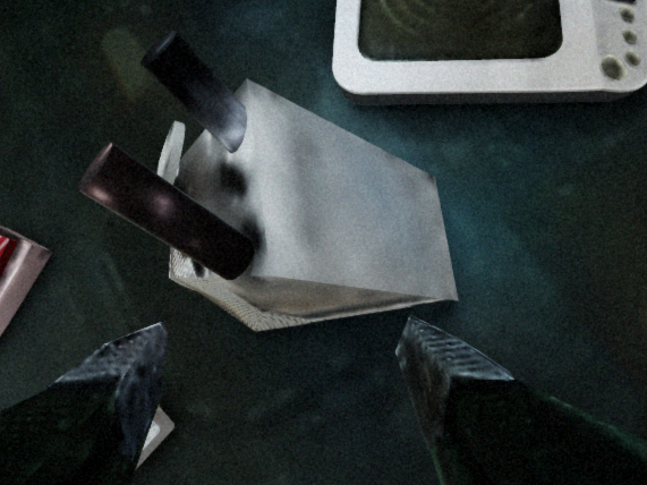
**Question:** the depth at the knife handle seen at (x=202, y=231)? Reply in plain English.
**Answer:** In this image, the depth of the knife handle seen at (x=202, y=231) is roughly 0.138 metres.

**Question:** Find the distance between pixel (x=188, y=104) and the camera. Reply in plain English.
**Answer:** Pixel (x=188, y=104) is at a depth of 0.150 metres.

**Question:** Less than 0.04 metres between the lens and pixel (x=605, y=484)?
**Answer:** no

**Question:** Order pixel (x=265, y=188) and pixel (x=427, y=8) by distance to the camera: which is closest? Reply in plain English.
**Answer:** Comparing pixel (x=265, y=188) and pixel (x=427, y=8), the smaller distance from the camera belongs to pixel (x=265, y=188).

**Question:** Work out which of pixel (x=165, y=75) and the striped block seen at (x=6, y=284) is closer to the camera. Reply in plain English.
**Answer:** Of pixel (x=165, y=75) and the striped block seen at (x=6, y=284), the one in front from the camera's view is pixel (x=165, y=75).

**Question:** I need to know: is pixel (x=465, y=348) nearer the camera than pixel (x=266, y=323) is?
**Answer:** yes

